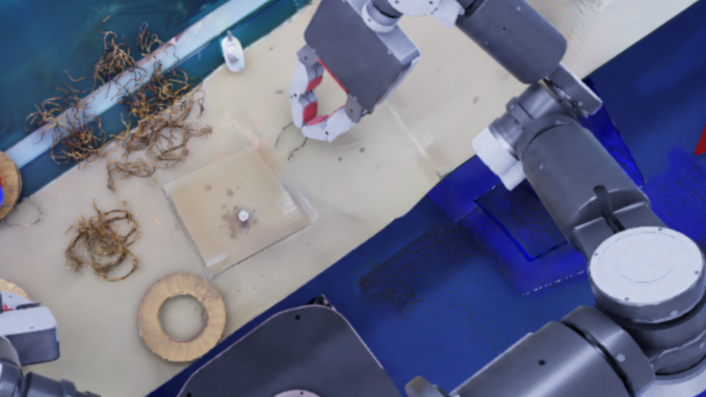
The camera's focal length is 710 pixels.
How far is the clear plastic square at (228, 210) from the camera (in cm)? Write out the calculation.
Real size ~ 17.0 cm
Edge pixels: (186, 232), (281, 183)
Apparent size = sqrt((281 - 186)**2 + (232 - 183)**2) = 107 px
Distance = focal length * real size / apparent size = 710 * 17.0 / 107 = 112.8 cm
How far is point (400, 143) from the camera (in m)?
1.150
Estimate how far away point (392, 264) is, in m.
1.921
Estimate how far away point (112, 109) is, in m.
1.155
